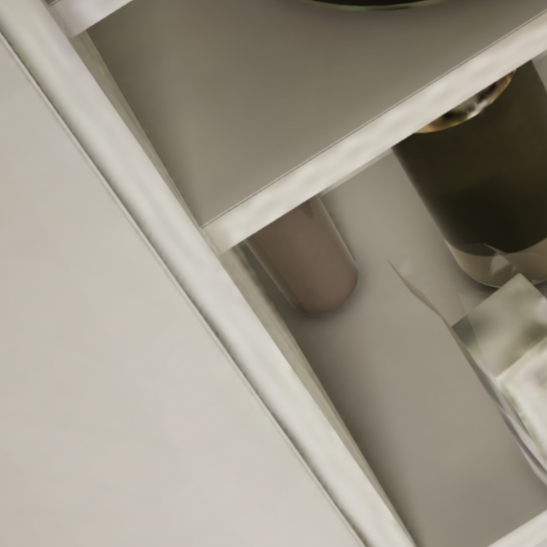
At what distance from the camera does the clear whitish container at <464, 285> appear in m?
1.16 m
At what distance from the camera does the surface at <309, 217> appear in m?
1.32 m
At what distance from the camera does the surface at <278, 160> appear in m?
1.07 m
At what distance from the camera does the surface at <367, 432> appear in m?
1.31 m
